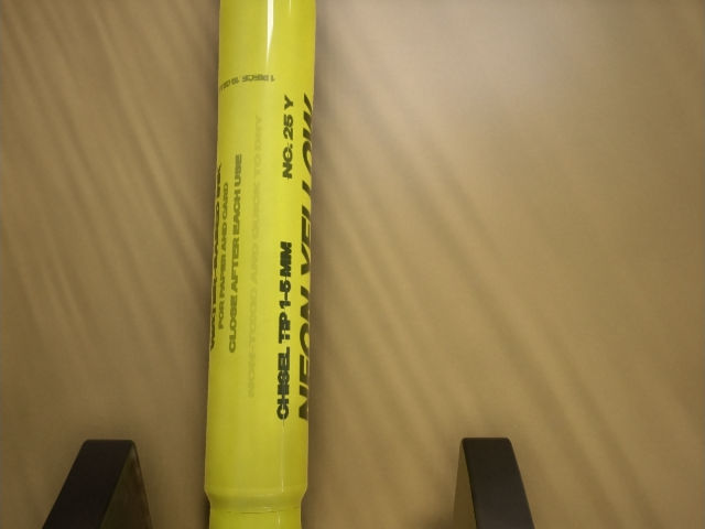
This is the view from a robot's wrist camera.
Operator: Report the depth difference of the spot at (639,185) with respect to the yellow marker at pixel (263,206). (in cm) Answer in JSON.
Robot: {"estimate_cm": 2}
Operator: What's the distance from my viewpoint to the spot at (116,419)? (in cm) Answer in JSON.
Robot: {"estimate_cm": 12}
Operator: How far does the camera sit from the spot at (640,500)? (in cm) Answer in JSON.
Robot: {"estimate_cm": 12}
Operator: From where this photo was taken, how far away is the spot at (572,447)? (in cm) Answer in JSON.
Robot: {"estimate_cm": 13}
